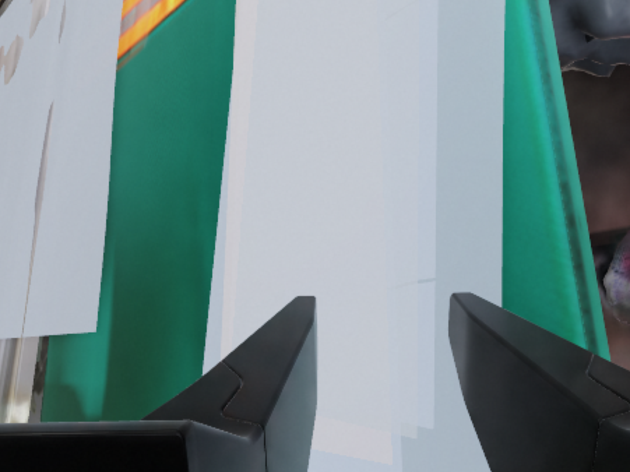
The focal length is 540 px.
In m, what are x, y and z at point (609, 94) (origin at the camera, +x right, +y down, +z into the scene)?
(0.502, -0.243, 0.902)

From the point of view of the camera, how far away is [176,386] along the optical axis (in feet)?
0.932

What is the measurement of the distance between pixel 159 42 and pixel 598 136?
31.67 inches

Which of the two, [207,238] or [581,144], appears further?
[581,144]

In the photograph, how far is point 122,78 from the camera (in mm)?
403

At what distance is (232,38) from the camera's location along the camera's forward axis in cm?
29.2

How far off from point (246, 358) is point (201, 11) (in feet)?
0.969

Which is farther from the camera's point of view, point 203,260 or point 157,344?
point 157,344

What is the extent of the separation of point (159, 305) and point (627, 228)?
0.805 metres

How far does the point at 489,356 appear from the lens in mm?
89

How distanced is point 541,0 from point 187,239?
207 millimetres

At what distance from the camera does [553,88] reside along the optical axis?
0.525ft

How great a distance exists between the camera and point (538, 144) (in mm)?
156

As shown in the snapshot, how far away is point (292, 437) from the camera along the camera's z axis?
79mm

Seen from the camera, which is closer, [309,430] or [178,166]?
[309,430]

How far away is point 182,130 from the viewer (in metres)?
0.320

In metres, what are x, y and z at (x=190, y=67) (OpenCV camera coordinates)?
(-0.076, -0.103, 0.324)

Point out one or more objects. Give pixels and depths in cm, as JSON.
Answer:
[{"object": "flat white sheet", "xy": [213, 323], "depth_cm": 25.3}]
